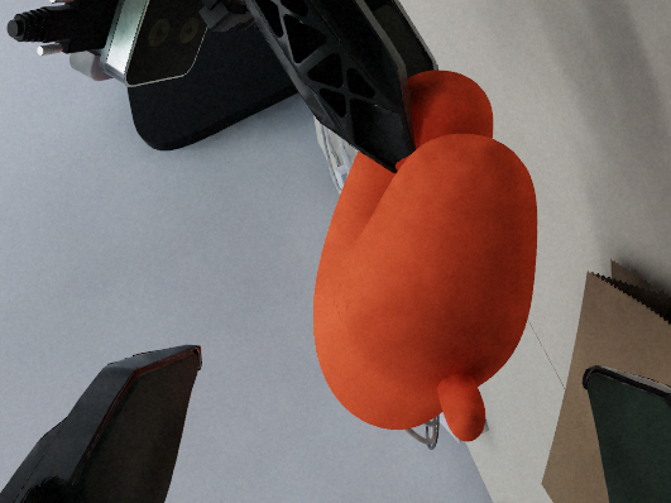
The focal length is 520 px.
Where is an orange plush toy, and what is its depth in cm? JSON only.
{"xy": [455, 212], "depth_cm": 9.6}
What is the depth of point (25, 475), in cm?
6.2
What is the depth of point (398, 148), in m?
0.134
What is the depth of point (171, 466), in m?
0.090
